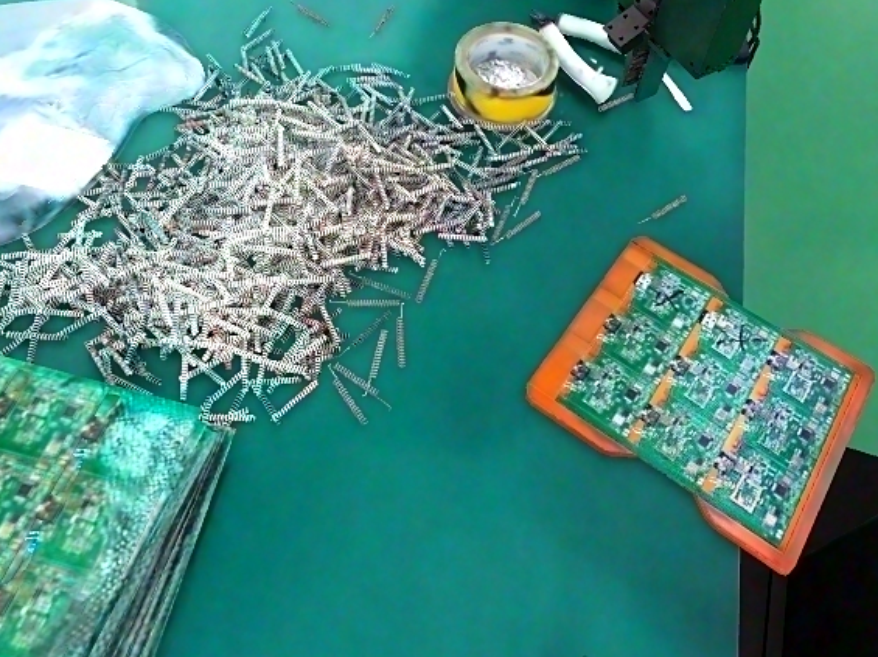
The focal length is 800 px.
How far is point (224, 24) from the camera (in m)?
0.80
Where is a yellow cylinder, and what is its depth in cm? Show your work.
Location: (490, 86)
Edges: (454, 69), (555, 78)
Size in the image = sqrt((555 - 454)^2 + (78 - 69)^2) = 101 px
Physical size ≈ 9.3 cm
Distance from the camera = focal length * physical size / size in the image = 800 * 9.3 / 101 = 73.7 cm
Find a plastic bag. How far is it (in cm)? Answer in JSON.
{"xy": [70, 78], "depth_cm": 70.0}
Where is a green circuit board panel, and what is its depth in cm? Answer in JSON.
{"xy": [184, 454], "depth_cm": 49.4}
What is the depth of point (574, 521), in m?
0.55
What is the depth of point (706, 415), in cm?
59.3
